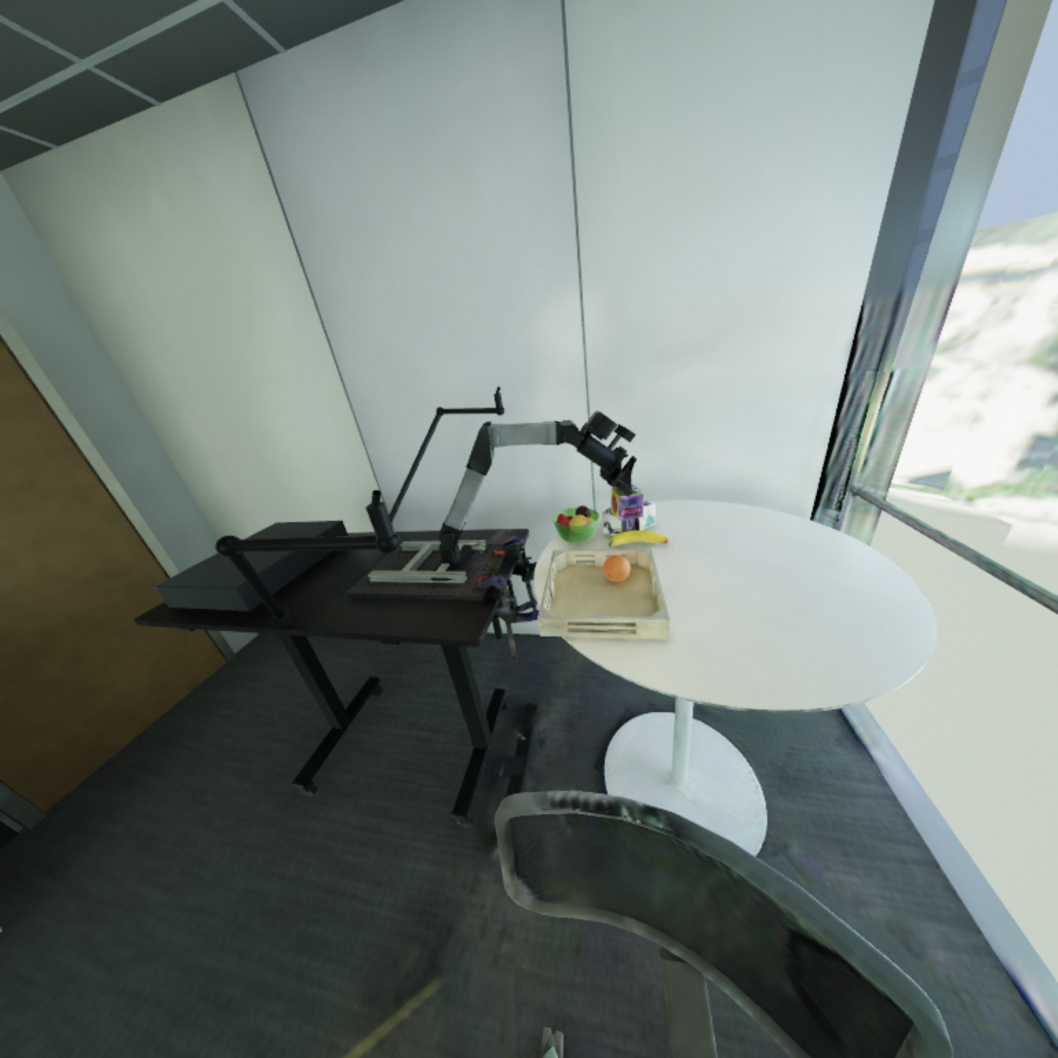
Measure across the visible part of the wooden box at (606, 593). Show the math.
Real size ~ 28.0 cm
Endpoints: (542, 593), (662, 593)
Apparent size = 662 - 542 = 120 px
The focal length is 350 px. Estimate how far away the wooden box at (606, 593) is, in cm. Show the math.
Distance = focal length * real size / apparent size = 350 * 28.0 / 120 = 81.7 cm
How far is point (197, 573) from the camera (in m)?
1.184
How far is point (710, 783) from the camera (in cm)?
141.6
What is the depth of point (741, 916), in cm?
44.6
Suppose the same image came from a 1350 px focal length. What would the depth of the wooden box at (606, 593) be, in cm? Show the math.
Distance = focal length * real size / apparent size = 1350 * 28.0 / 120 = 315.0 cm
